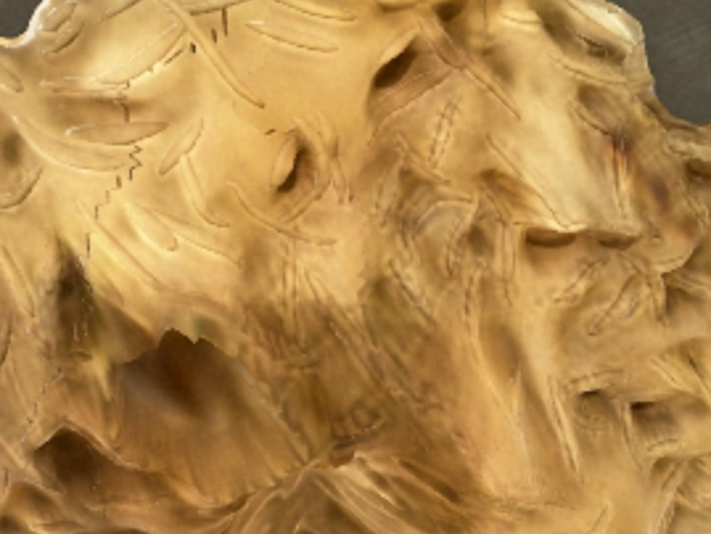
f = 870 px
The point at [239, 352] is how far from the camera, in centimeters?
8.3
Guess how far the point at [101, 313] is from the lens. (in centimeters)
9.1
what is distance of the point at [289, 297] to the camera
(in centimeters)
8.8
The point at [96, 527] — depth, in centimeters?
9.5
